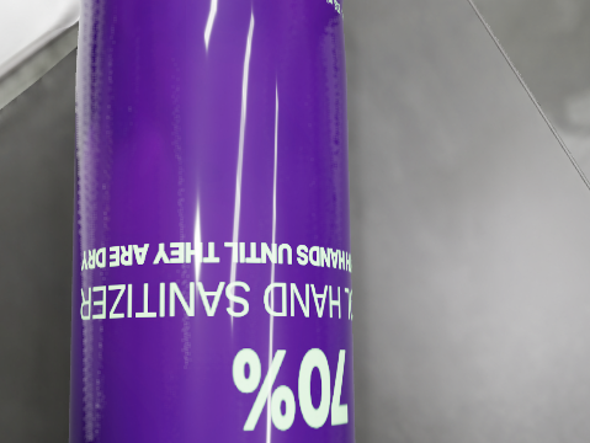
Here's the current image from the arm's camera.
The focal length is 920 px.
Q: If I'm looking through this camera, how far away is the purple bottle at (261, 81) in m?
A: 0.141 metres
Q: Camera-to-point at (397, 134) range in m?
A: 0.206 metres
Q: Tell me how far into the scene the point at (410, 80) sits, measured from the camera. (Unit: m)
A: 0.205 metres
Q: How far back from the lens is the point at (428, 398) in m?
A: 0.213 metres
